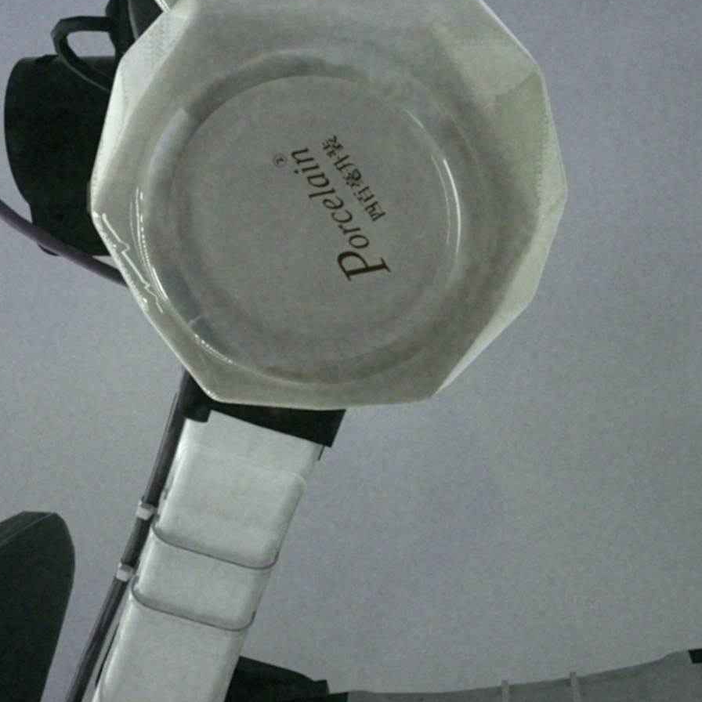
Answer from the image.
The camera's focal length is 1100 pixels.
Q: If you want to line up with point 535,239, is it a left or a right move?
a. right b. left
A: a
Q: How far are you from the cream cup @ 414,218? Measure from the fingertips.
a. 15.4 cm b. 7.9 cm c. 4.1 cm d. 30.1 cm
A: c
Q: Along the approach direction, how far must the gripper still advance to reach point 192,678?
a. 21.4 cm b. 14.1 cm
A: b
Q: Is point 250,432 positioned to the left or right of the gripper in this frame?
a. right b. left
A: b
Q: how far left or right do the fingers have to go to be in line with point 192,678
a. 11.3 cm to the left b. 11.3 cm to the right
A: a
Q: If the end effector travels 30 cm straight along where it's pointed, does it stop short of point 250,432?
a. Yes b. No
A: b
